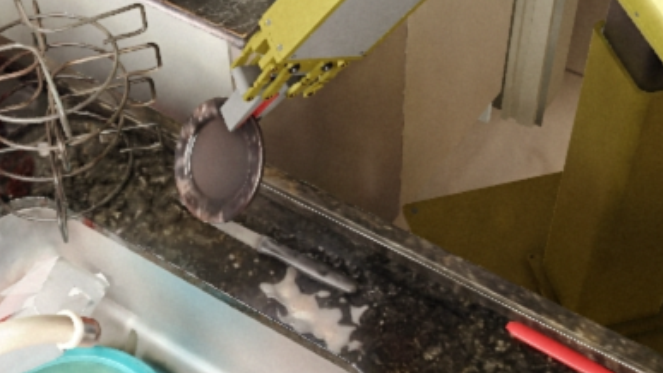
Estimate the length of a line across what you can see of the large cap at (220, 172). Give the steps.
Real size ≈ 11.2 cm
Endpoints: (220, 97), (220, 223)
Size in pixels = 223 - 97 = 126 px
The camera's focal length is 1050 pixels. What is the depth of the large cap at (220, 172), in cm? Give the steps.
Distance from the camera = focal length * real size / size in pixels = 1050 * 11.2 / 126 = 93.3 cm
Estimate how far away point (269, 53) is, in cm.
80.8
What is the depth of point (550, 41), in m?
2.13
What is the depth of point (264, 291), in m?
1.00
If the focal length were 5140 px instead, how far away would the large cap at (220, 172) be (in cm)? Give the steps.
Distance from the camera = focal length * real size / size in pixels = 5140 * 11.2 / 126 = 456.9 cm
